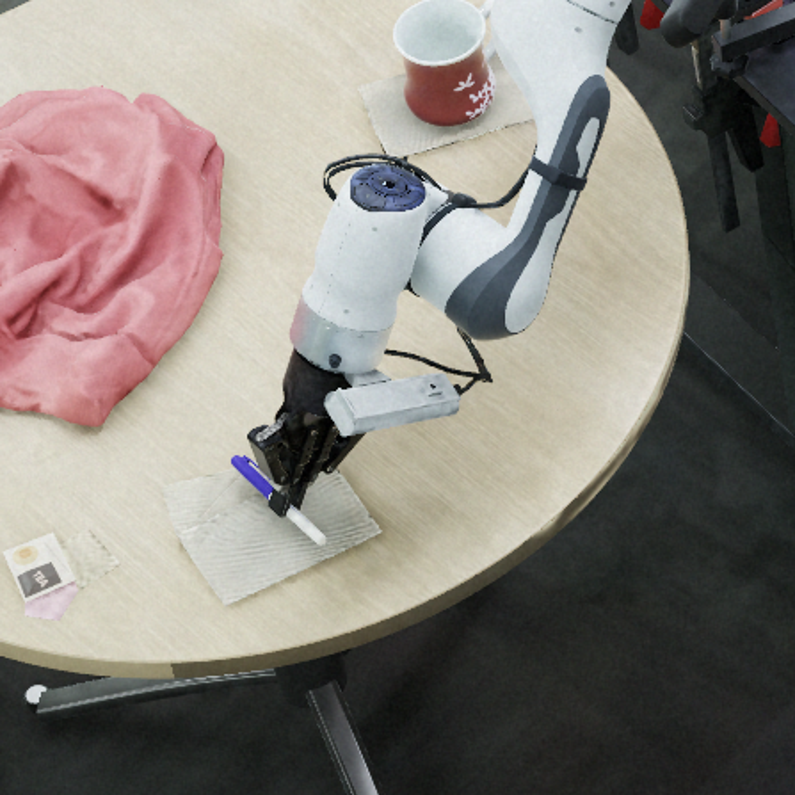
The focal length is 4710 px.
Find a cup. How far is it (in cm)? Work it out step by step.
Position in the image: (441, 34)
Opposite edges: (404, 63), (486, 63)
Size in the image = 486 − 404 = 82 px
Actual size ≈ 8.3 cm
Depth = focal length × actual size / size in the image = 4710 × 8.3 / 82 = 476.7 cm
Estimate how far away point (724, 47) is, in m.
4.013
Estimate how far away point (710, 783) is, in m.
5.055
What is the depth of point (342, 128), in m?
4.708
